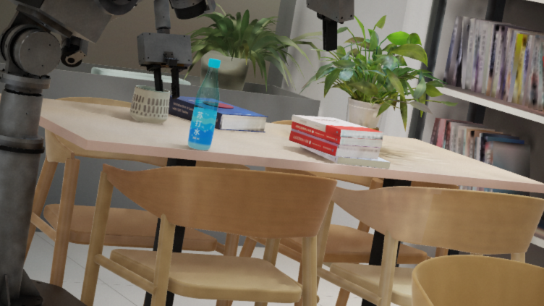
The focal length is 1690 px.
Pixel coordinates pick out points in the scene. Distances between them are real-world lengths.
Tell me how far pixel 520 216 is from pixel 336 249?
0.671m

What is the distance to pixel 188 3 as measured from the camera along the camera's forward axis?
3.801 m

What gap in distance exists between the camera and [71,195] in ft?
14.706

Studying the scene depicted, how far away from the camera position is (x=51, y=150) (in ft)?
15.186

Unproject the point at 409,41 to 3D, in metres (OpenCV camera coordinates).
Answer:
(0.389, -0.316, 4.798)

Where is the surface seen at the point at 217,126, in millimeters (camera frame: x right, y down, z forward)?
(-151, -72, 4689)

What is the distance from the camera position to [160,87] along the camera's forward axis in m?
4.596

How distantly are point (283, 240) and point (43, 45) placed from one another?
123.7 centimetres

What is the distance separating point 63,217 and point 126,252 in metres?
0.226

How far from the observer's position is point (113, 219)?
4799 millimetres

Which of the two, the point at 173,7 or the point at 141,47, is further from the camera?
the point at 141,47

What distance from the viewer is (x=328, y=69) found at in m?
4.830

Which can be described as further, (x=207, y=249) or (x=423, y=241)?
(x=207, y=249)

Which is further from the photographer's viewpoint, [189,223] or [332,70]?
[332,70]

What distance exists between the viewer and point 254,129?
15.673 feet

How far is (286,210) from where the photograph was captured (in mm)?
4132

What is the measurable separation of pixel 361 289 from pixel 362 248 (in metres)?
0.510
